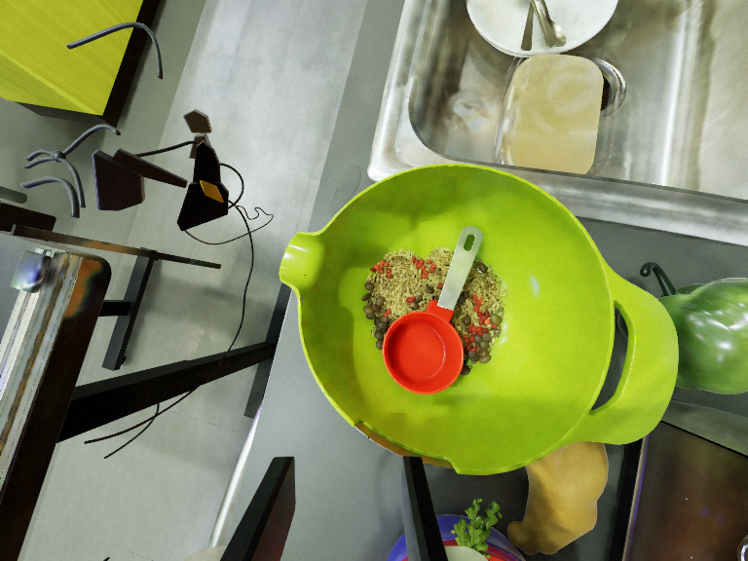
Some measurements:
lateral correction for the red measuring cup at [428, 363]:
6 centimeters right.
shift to point the gripper at the green bowl at [567, 330]:
14 centimeters right and 3 centimeters up.
Vertical direction from the gripper axis to the spot at [451, 330] in wrist view:
Up.
the spot at [503, 245] left or right of hand:
Right.
lateral gap from the gripper to the spot at [451, 330]:
7 centimeters right.
finger-to-spot at [379, 271] gap:
16 centimeters.
